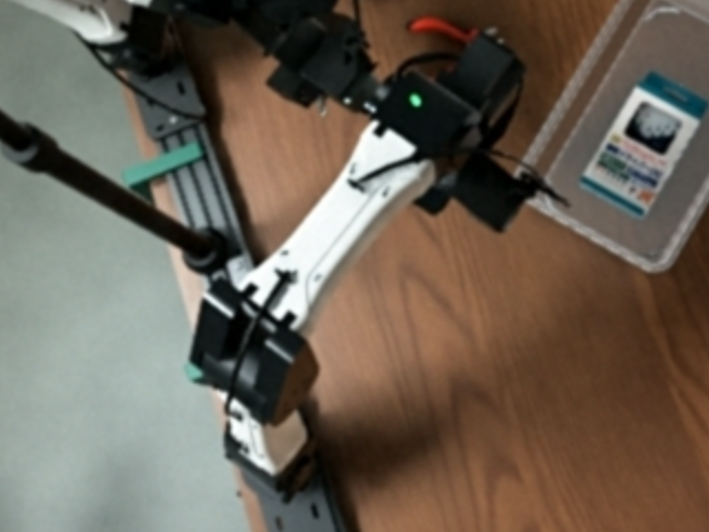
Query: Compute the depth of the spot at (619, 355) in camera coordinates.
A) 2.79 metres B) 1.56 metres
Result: B) 1.56 metres
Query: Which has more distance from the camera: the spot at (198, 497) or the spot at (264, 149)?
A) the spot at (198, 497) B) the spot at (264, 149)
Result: A) the spot at (198, 497)
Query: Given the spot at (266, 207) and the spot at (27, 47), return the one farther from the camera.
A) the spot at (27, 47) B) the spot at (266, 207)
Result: A) the spot at (27, 47)
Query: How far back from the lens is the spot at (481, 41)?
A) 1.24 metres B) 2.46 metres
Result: A) 1.24 metres
